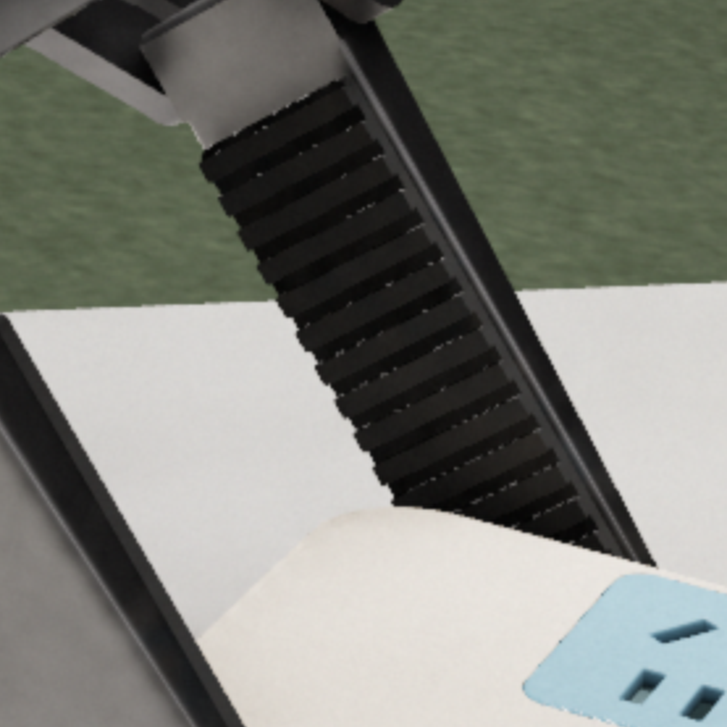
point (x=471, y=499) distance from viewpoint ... 21in
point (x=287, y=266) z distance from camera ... 21in
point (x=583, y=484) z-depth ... 21in
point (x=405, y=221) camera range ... 21in
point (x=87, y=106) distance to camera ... 97in
